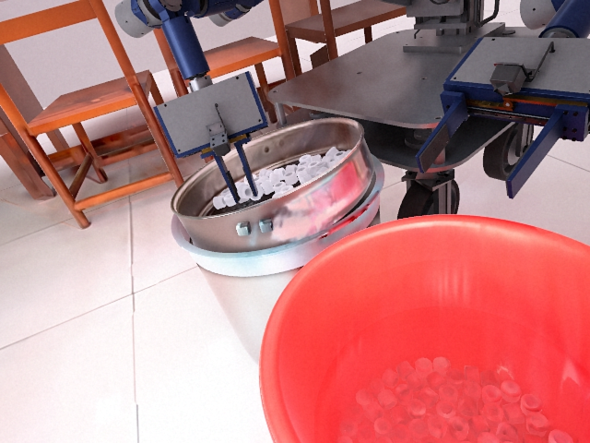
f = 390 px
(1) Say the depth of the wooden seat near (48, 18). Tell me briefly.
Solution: I'd estimate 1060 millimeters.
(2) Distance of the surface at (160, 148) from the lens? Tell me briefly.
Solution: Approximately 1309 millimeters.
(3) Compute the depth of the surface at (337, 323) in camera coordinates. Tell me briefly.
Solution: I'd say 515 millimeters.
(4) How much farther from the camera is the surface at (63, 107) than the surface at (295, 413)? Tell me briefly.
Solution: Just about 948 millimeters.
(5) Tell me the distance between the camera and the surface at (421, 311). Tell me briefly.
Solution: About 564 millimeters.
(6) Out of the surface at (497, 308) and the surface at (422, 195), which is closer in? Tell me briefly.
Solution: The surface at (497, 308).
